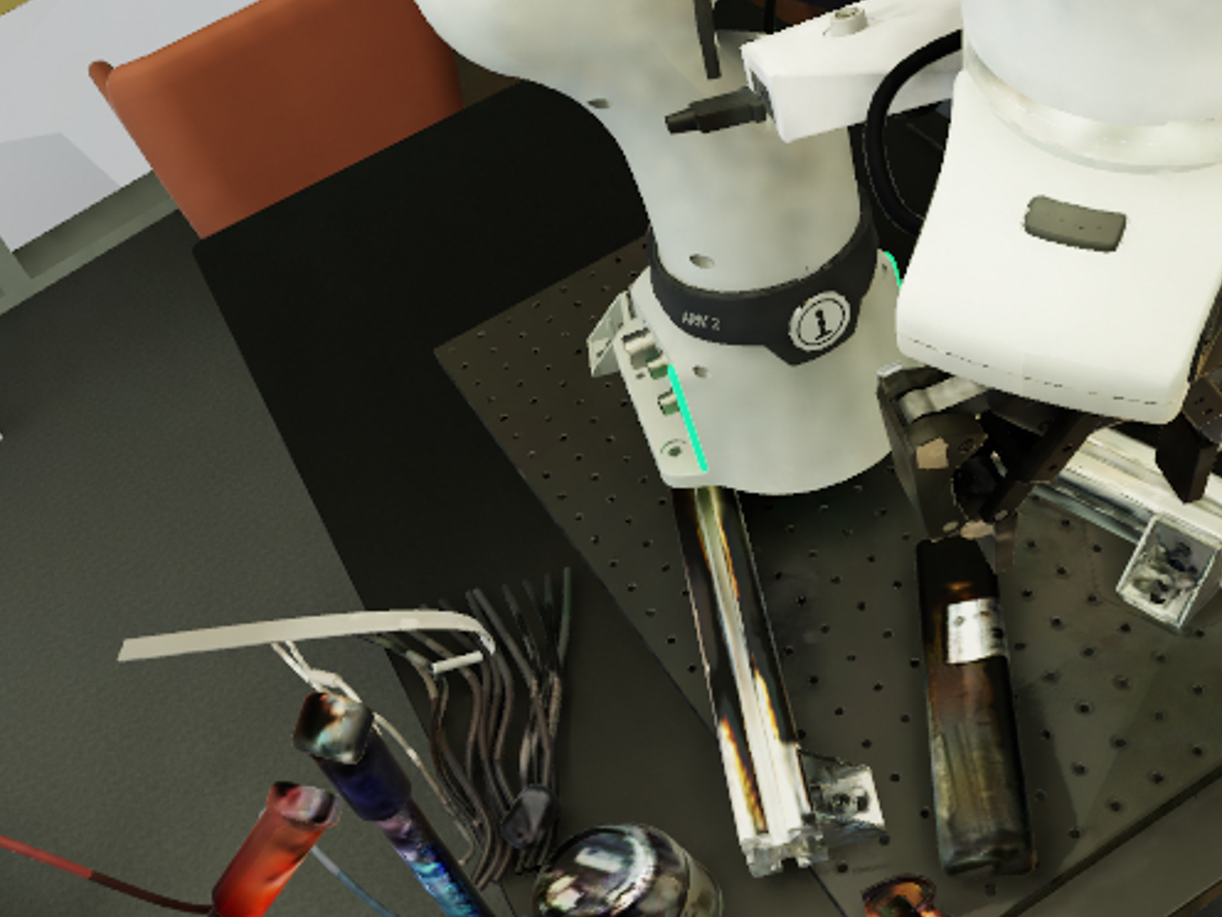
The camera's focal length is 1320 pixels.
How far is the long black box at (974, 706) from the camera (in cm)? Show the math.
Physical size ≈ 4.4 cm
Edges: (926, 711), (1014, 702)
Size in pixels = √((1014 − 926)² + (711 − 702)²) = 88 px
Depth = focal length × physical size ÷ size in pixels = 1320 × 4.4 ÷ 88 = 66.0 cm
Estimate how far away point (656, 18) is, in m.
0.558
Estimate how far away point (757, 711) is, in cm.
70.2
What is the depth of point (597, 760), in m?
0.752
